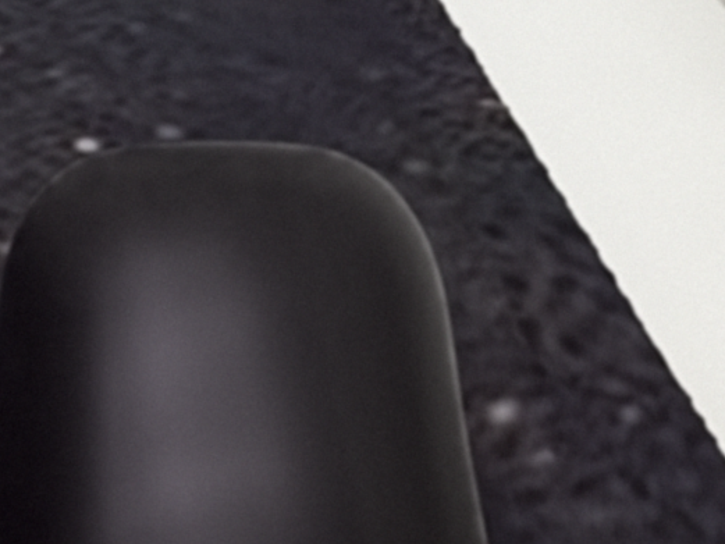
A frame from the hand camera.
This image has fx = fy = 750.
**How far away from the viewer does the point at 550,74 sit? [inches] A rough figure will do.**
9 inches

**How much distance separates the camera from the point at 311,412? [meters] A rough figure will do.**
0.08 meters

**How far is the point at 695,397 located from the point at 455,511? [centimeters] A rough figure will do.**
11 centimeters

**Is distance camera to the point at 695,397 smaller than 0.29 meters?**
Yep

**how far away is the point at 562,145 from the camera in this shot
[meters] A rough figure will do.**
0.21 meters

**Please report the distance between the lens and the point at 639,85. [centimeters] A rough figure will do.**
23 centimeters

